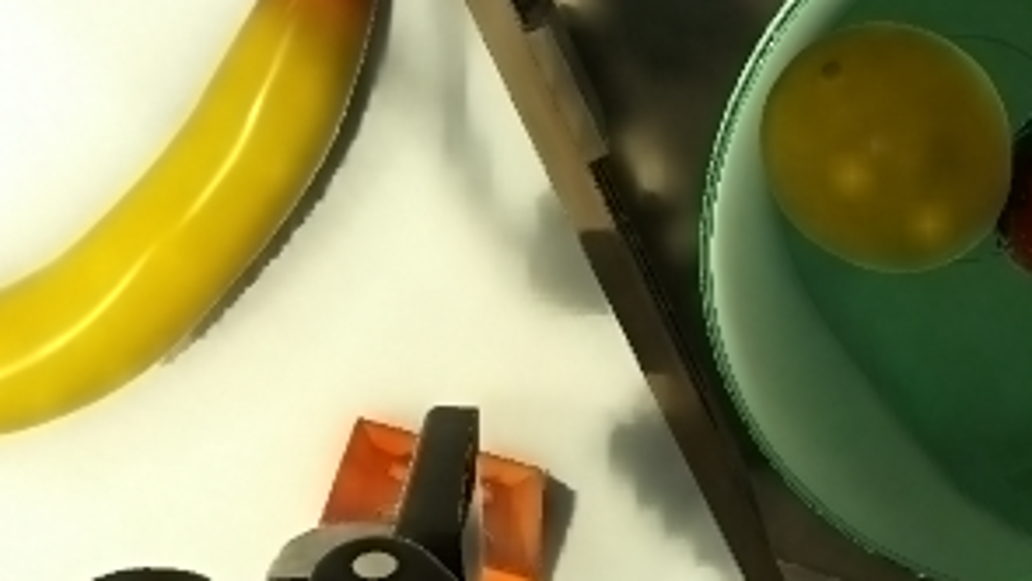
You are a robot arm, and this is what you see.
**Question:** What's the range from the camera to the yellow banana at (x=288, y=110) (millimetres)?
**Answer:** 276 millimetres, roughly.

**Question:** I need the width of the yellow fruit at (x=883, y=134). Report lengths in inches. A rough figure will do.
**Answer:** Maybe 2 inches.

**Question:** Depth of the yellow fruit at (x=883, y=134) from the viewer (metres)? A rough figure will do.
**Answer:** Looks like 0.25 metres.

